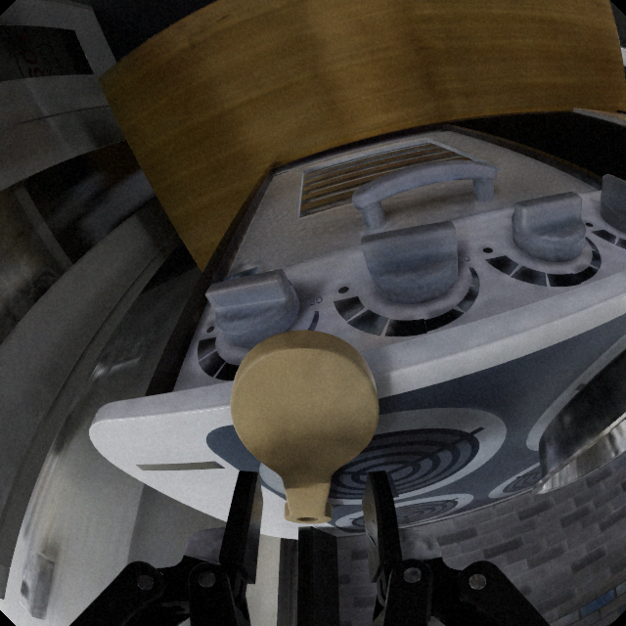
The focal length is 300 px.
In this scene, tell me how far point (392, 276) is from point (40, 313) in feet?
1.628

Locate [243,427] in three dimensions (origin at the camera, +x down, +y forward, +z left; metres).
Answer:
(0.031, 0.076, 0.019)

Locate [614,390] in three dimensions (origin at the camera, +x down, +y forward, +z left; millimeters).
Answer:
(28, 66, -110)

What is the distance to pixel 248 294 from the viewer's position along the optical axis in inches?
4.84

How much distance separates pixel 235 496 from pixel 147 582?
0.138 ft

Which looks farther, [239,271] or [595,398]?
[239,271]

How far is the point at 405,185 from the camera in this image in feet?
0.511

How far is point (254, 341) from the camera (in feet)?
0.396

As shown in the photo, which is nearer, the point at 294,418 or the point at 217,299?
the point at 294,418

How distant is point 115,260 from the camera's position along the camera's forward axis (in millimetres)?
513

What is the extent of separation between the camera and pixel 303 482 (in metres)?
0.099

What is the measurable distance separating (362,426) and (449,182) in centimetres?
20.9

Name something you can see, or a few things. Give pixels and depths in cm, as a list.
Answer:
- stove knob (553, 238): 9.4 cm
- wooden spoon (323, 397): 6.7 cm

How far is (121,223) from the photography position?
0.547m

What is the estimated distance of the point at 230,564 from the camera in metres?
0.060

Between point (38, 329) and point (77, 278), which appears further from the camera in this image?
point (77, 278)

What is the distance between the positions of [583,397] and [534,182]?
17.1cm

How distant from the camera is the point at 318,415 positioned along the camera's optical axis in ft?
0.229
